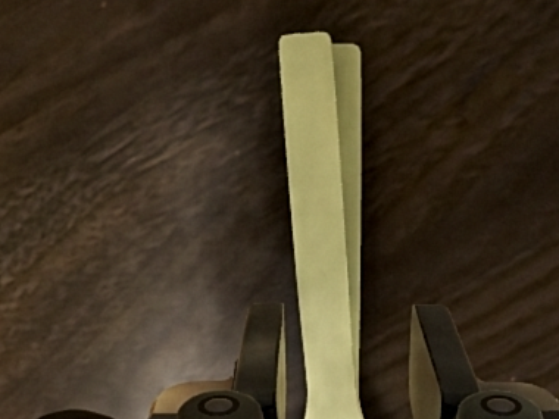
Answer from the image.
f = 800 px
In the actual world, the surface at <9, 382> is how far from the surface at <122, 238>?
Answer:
5.4 centimeters.
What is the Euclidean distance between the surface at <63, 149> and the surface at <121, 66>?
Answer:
2.5 centimeters.
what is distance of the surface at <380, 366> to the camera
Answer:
20.8 centimeters.
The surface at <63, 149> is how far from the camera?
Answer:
19.5 centimeters.
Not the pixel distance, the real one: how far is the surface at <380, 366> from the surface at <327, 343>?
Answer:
2.4 centimeters.
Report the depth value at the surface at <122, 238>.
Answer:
20.1 centimeters.
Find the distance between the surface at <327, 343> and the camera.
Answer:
19.2 centimeters.
